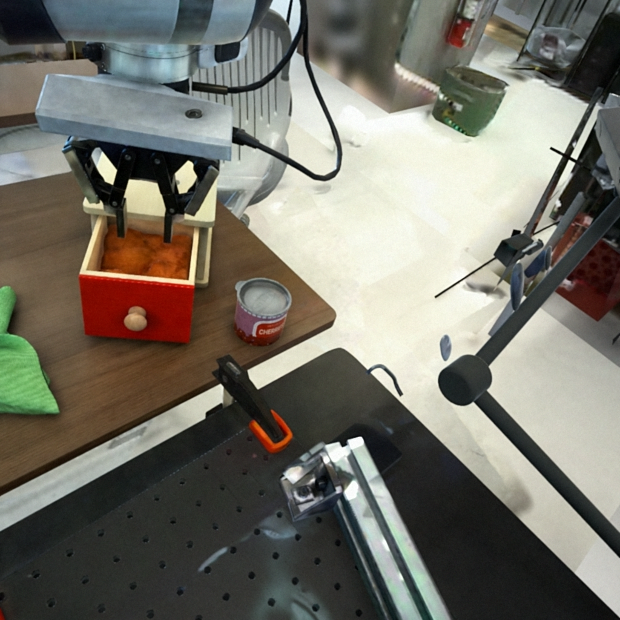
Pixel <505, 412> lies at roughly 43.5 centimetres from the camera.
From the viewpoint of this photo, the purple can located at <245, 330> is 63.8 centimetres away.
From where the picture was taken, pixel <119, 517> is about 43.9 centimetres away.
